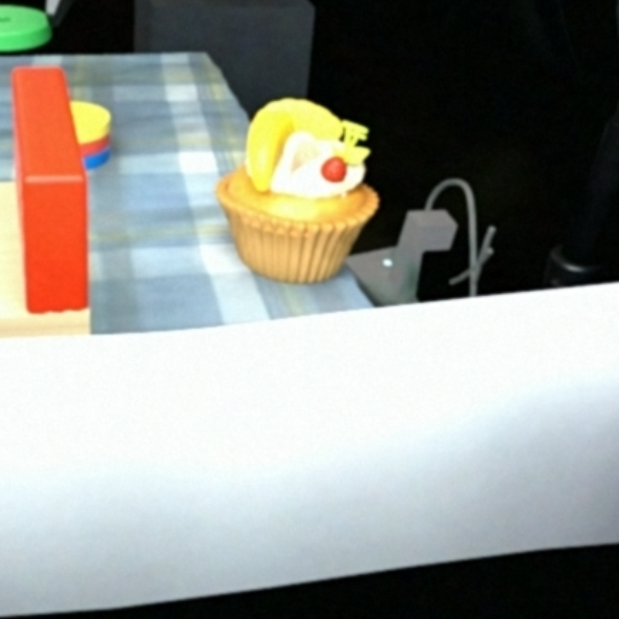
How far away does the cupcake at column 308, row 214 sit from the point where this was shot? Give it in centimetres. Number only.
43.4
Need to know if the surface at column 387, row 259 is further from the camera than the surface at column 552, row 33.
yes
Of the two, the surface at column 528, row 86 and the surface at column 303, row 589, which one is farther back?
surface at column 528, row 86
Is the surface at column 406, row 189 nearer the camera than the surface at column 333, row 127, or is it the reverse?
surface at column 333, row 127
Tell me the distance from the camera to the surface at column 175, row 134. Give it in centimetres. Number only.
59.4
